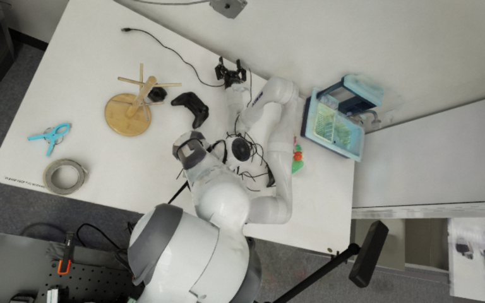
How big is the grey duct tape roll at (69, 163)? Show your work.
Actual span ≈ 10.4 cm
Opposite edges: (54, 192), (74, 162)
Apparent span = sqrt((74 - 54)^2 + (192 - 162)^2) = 36 px
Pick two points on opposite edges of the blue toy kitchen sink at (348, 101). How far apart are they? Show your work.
Actual span ≈ 38.9 cm
Opposite edges: (325, 148), (362, 75)
Apparent span = sqrt((362 - 325)^2 + (148 - 75)^2) = 82 px
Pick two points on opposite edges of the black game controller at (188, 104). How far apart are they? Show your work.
Actual span ≈ 14.3 cm
Opposite edges: (179, 95), (204, 121)
Apparent span = sqrt((204 - 179)^2 + (121 - 95)^2) = 36 px
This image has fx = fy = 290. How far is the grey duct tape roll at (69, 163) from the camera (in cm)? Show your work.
Distance = focal length * actual span / apparent span = 290 * 10.4 / 36 = 83.8 cm
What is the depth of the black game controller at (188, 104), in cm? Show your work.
Distance = focal length * actual span / apparent span = 290 * 14.3 / 36 = 115.2 cm
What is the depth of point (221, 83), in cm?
133.4
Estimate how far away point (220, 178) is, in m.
0.512
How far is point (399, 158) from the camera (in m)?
1.514
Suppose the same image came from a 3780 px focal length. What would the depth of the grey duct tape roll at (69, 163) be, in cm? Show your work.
Distance = focal length * actual span / apparent span = 3780 * 10.4 / 36 = 1092.0 cm
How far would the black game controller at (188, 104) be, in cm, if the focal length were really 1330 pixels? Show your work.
Distance = focal length * actual span / apparent span = 1330 * 14.3 / 36 = 528.3 cm
